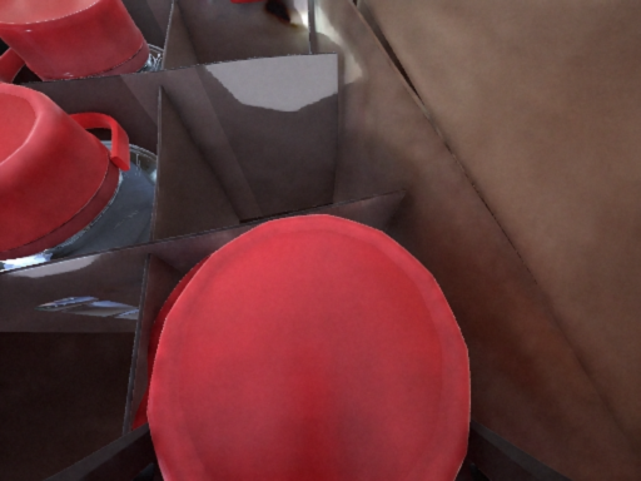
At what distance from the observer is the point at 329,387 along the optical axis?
0.218 feet

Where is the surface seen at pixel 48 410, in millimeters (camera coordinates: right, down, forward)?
(-267, 166, 211)

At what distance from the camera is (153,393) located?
0.063m

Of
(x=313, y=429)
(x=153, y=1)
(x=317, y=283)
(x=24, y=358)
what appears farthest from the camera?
(x=153, y=1)

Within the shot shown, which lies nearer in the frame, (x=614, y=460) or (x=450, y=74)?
(x=614, y=460)

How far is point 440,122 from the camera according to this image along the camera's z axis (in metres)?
0.108

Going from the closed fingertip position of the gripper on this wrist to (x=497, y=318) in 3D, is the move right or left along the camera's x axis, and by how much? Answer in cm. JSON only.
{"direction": "right", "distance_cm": 8.1}

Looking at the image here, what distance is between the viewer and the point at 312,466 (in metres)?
0.057

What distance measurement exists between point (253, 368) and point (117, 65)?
313 millimetres

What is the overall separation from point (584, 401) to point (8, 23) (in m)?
0.417

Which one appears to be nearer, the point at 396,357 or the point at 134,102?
the point at 396,357

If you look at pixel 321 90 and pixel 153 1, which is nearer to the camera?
pixel 321 90

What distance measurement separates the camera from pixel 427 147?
0.119 meters

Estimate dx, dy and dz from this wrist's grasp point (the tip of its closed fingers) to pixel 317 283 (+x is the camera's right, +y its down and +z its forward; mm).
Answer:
(1, -50, 4)

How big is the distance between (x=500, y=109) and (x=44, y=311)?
1.009ft

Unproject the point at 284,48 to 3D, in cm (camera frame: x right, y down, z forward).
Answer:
(-5.3, -28.7, 32.1)

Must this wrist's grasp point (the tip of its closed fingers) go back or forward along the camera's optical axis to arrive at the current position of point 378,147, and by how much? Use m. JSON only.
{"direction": "forward", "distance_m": 0.099}

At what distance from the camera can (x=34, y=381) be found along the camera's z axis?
0.206 m

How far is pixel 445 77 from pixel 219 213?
272 mm

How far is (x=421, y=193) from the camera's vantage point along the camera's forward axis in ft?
0.436

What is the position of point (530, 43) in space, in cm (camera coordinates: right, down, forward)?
(7.1, -6.7, 7.3)

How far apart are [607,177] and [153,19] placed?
44.2 centimetres

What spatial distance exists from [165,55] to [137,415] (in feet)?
0.962

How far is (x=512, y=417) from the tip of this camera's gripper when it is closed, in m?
0.091

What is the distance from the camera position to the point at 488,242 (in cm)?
9.3

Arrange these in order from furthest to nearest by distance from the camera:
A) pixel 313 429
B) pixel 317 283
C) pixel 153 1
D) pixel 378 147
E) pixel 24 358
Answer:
1. pixel 153 1
2. pixel 24 358
3. pixel 378 147
4. pixel 317 283
5. pixel 313 429

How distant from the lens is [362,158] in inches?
8.89
